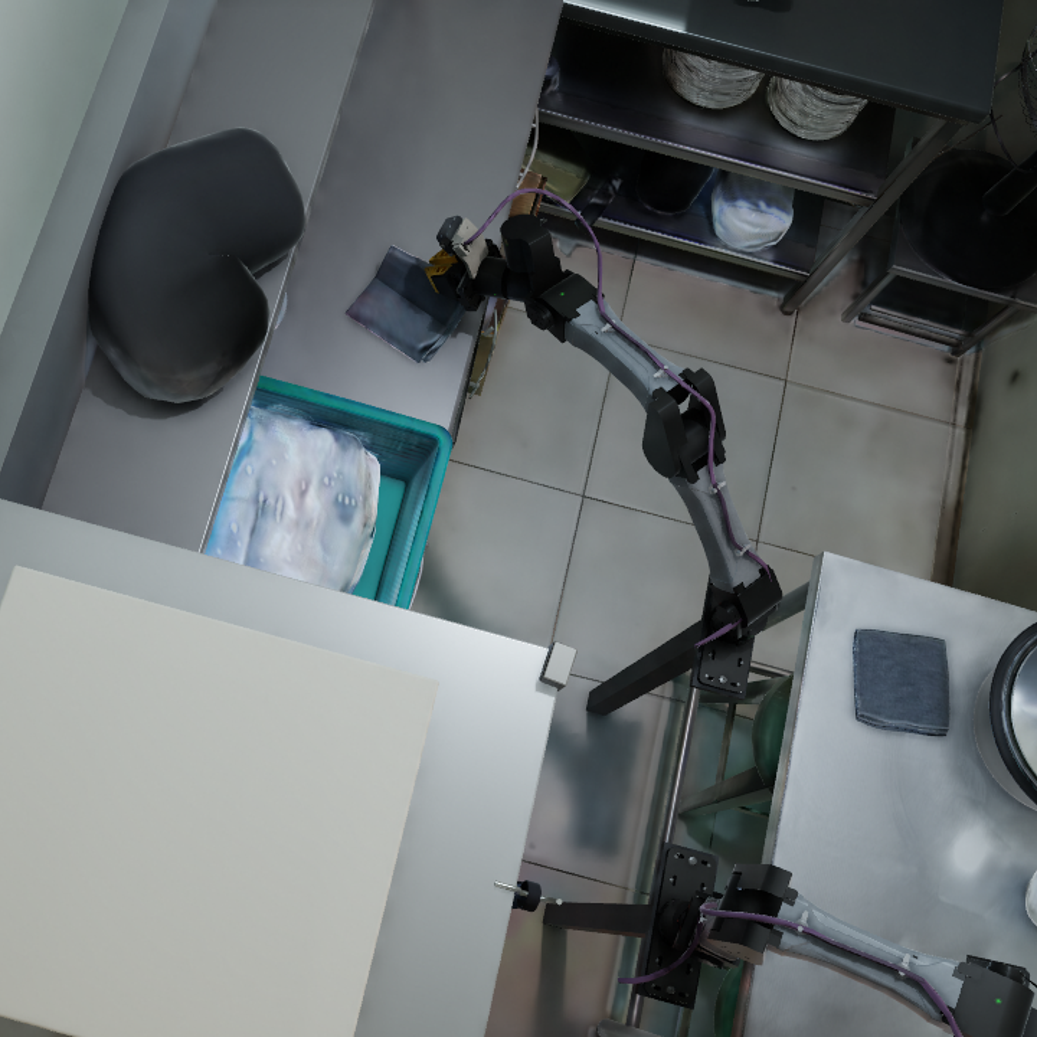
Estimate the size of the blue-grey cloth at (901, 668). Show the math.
Real span: about 14.5 cm
Endpoints: (901, 633), (901, 731)
Apparent span = 731 - 633 = 98 px
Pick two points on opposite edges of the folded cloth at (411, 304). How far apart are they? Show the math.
Real span: about 14.9 cm
Endpoints: (373, 278), (451, 332)
Apparent span = sqrt((451 - 373)^2 + (332 - 278)^2) = 95 px
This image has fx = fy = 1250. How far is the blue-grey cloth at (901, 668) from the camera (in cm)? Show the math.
Distance = focal length * real span / apparent span = 1250 * 14.5 / 98 = 184.9 cm
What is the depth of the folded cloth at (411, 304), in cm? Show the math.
Distance = focal length * real span / apparent span = 1250 * 14.9 / 95 = 196.1 cm
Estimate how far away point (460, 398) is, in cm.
190.3
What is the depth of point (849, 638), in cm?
187.9
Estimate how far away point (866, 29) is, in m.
2.148
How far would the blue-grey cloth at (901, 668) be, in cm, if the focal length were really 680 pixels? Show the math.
Distance = focal length * real span / apparent span = 680 * 14.5 / 98 = 100.6 cm
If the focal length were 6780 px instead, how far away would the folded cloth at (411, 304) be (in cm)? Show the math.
Distance = focal length * real span / apparent span = 6780 * 14.9 / 95 = 1063.4 cm
